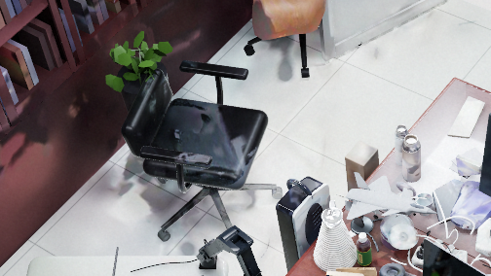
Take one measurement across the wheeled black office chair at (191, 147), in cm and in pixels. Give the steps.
True size ~ 61.0 cm
Endpoints: (142, 165), (267, 122)
Apparent size = sqrt((267 - 142)**2 + (165 - 122)**2) = 132 px
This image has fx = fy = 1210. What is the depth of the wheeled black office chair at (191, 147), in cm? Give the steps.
Distance = focal length * true size / apparent size = 1210 * 61.0 / 132 = 559.2 cm
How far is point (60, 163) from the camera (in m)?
5.866
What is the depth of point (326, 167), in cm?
600.0
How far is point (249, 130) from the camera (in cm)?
552.8
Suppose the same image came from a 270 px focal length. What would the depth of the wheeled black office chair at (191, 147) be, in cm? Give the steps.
Distance = focal length * true size / apparent size = 270 * 61.0 / 132 = 124.8 cm
